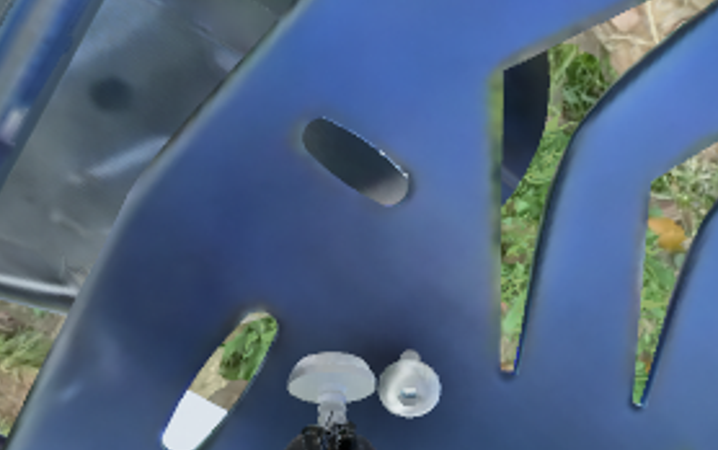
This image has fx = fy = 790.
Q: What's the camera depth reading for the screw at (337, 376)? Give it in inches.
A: The screw at (337, 376) has a depth from the camera of 3.8 inches.
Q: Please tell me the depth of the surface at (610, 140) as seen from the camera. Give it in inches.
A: In this image, the depth of the surface at (610, 140) is roughly 6.2 inches.
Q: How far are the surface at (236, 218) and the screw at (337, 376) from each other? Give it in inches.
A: The distance of the surface at (236, 218) from the screw at (337, 376) is about 2.2 inches.
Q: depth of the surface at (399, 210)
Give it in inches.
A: The camera sees the surface at (399, 210) at a depth of 5.9 inches.
